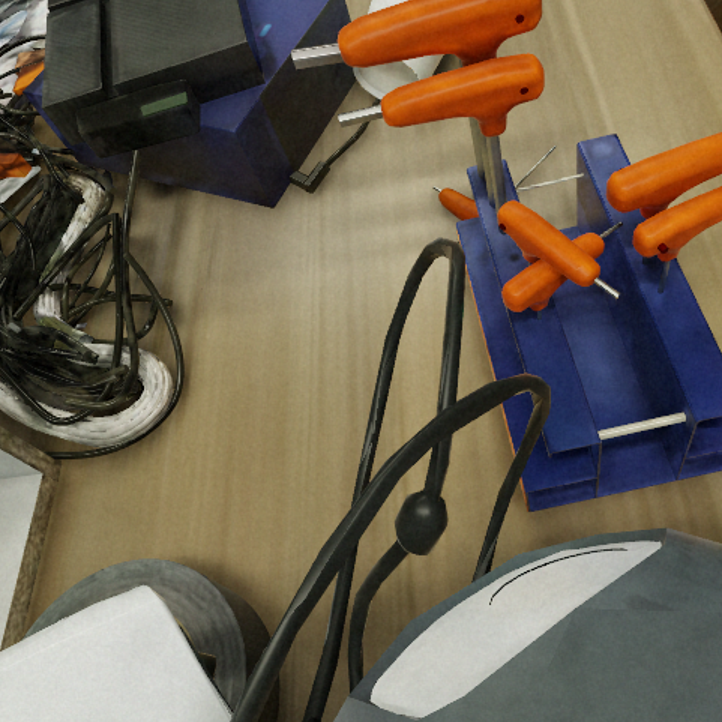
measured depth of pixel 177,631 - 18.8 centimeters
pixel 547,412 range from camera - 23.4 centimeters
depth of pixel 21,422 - 50.1 centimeters
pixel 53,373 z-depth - 50.1 centimeters
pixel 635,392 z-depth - 41.6 centimeters
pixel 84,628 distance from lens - 18.2 centimeters
